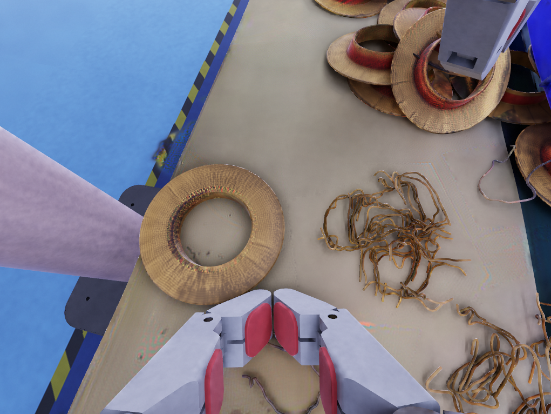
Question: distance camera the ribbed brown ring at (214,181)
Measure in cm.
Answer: roughly 23.6 cm

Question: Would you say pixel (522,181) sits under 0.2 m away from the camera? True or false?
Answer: false

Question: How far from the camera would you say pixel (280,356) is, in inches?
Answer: roughly 7.6 in

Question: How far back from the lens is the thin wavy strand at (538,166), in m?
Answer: roughly 0.240 m

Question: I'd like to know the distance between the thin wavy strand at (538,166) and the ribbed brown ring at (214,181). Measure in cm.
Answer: roughly 33.1 cm

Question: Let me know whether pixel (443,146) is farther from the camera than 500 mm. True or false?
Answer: false

